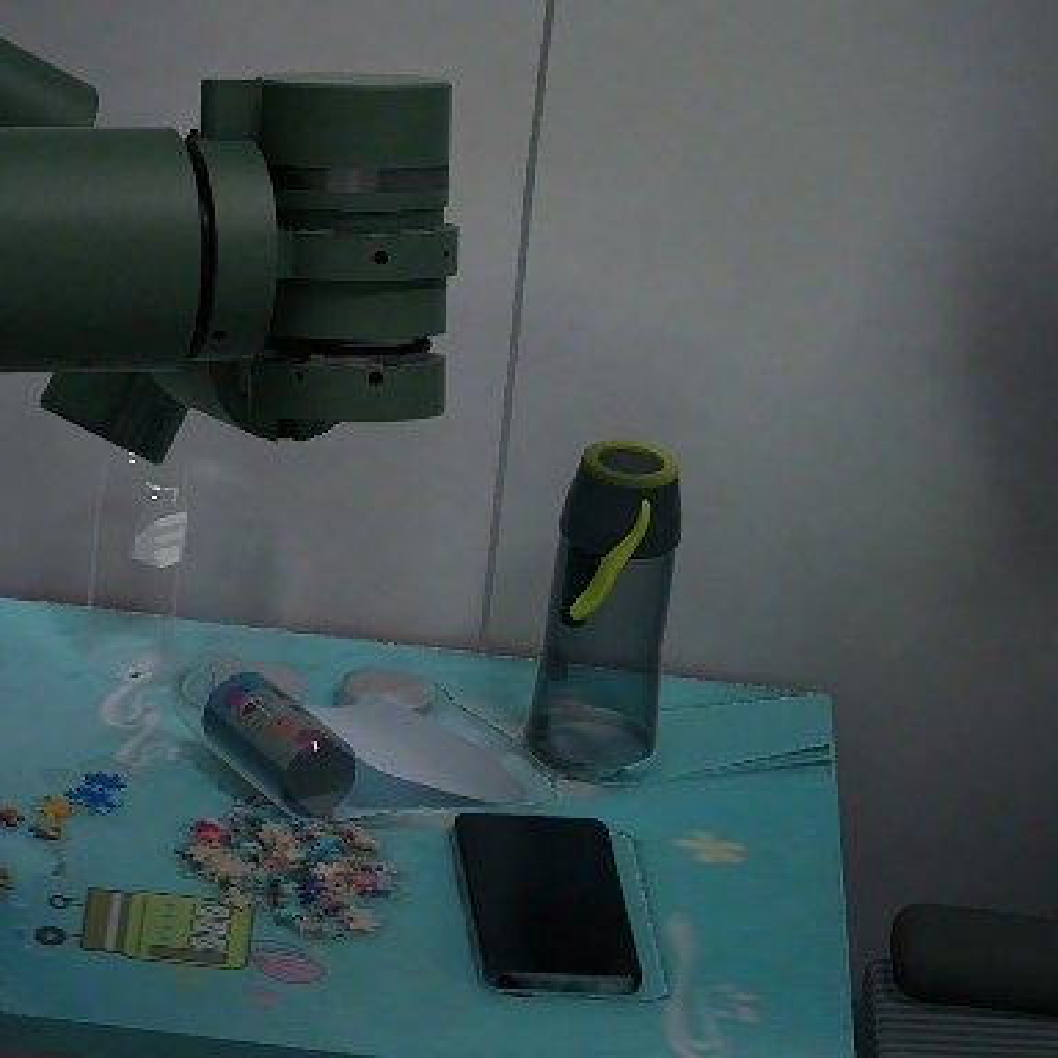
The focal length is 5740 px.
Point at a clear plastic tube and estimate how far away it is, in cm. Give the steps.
Position in the image: (119, 577)
Edge pixels: (93, 558), (178, 566)
Size in pixels = sqrt((178 - 93)^2 + (566 - 558)^2) = 85 px
Physical size ≈ 4.6 cm
Distance from the camera = focal length * physical size / size in pixels = 5740 * 4.6 / 85 = 310.6 cm
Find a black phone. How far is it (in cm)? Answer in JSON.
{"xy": [538, 924], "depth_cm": 292.0}
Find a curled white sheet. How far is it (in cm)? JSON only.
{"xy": [392, 750], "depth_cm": 306.9}
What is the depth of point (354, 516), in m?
3.187
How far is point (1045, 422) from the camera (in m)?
3.141
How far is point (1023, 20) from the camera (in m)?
3.042
